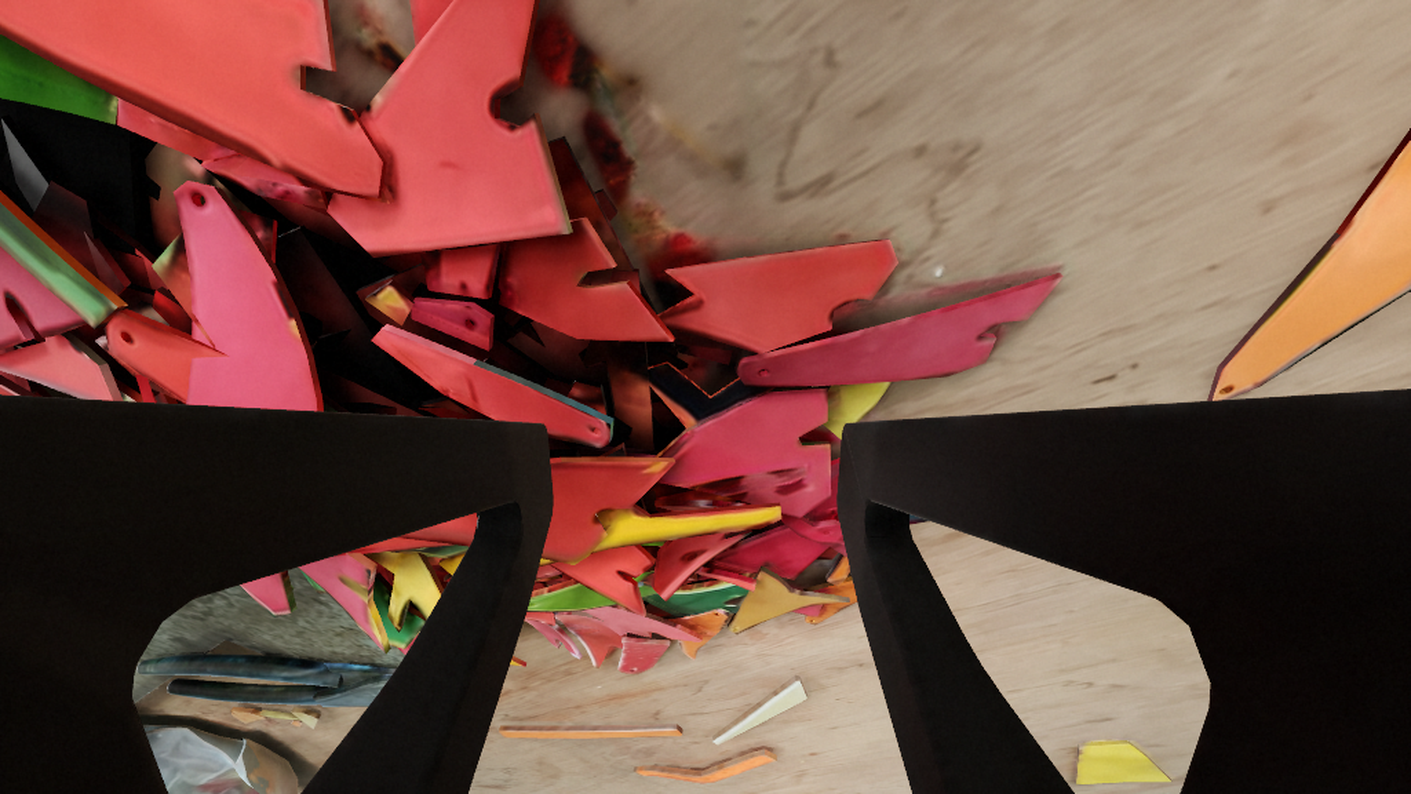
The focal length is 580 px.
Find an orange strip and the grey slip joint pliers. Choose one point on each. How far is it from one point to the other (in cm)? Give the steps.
Orange strip: at (582, 732), depth: about 33.9 cm
Grey slip joint pliers: at (360, 691), depth: about 26.2 cm
Offset in the image plane: about 10.5 cm
Depth offset = 33.9 - 26.2 = 7.7 cm
Distance = sqrt(offset in the image plane^2 + depth offset^2) = sqrt(10.5^2 + 7.7^2) = 13.0 cm
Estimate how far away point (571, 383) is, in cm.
14.1
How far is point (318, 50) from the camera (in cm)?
10.6
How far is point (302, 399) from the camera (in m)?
0.123
